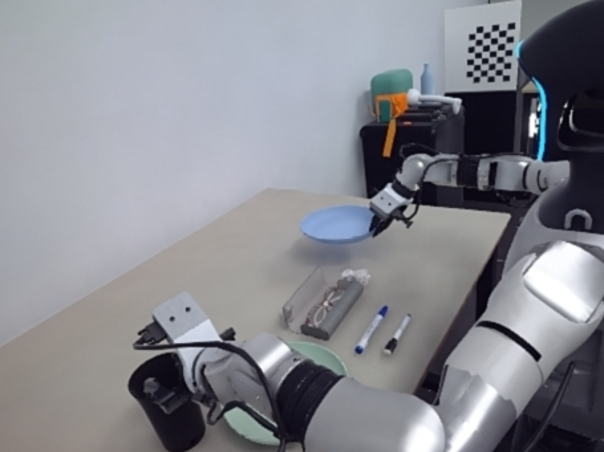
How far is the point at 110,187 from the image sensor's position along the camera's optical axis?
1.069m

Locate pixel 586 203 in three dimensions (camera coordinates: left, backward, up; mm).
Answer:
(-281, -416, 22)

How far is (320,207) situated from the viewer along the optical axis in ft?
4.359

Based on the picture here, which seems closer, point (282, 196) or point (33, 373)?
point (33, 373)

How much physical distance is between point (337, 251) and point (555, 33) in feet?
2.425

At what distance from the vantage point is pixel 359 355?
724 mm

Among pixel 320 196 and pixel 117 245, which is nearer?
pixel 117 245

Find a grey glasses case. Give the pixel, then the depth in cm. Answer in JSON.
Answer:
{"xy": [305, 301], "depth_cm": 85.8}

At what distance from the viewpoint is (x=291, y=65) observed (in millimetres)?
1558

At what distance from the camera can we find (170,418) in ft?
1.883

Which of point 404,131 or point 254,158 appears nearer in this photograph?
point 254,158

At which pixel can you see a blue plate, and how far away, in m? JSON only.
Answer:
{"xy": [352, 231], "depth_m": 1.005}

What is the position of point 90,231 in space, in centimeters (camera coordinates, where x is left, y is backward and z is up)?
(49.7, -104.3, -1.3)

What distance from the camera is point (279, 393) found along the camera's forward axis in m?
0.349

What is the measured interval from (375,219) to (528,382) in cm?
62.4

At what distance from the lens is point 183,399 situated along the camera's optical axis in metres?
0.489

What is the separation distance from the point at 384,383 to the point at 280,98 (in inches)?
44.63

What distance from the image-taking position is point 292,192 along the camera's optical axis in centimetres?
146.7

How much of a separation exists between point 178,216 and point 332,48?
3.226 feet
